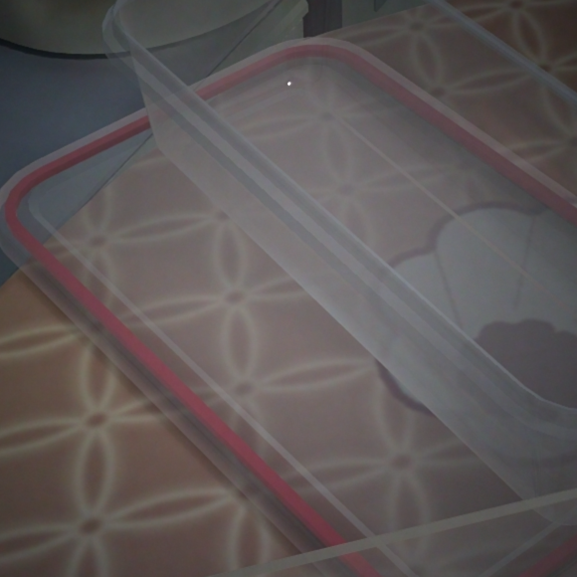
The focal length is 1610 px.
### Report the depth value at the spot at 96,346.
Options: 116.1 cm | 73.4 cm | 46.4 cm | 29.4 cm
46.4 cm

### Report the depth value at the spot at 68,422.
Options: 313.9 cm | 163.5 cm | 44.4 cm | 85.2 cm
44.4 cm

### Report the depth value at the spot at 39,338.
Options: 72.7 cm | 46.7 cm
46.7 cm

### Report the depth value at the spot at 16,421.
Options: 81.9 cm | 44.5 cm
44.5 cm

